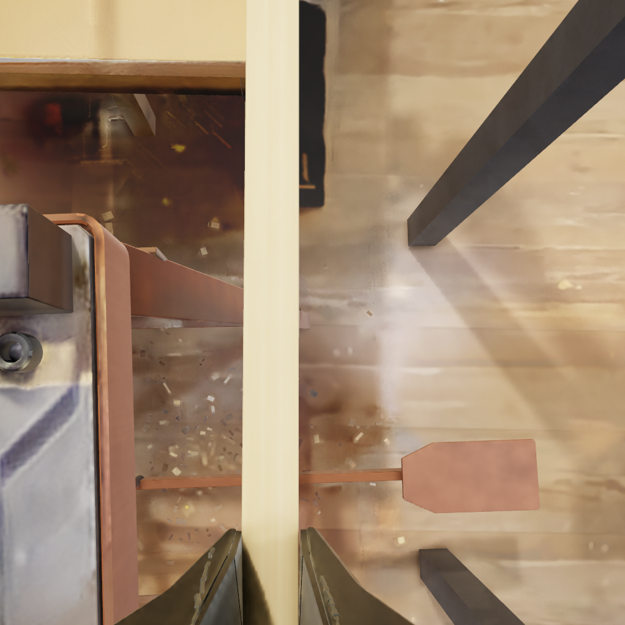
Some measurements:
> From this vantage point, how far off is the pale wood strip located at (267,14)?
approximately 122 mm
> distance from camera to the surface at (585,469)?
approximately 1149 mm
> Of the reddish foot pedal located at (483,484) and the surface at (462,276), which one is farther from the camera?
the surface at (462,276)
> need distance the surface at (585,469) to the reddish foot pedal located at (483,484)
approximately 535 mm
